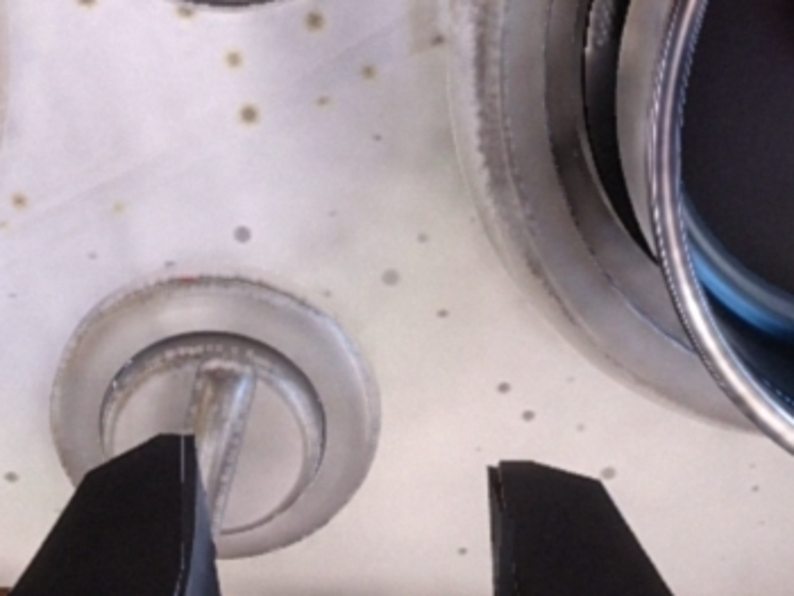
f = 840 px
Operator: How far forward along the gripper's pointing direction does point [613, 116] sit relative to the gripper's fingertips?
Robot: Approx. 4.2 cm.
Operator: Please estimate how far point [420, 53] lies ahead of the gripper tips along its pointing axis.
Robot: 6.0 cm forward.
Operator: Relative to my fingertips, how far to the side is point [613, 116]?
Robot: Should be 3.4 cm right.
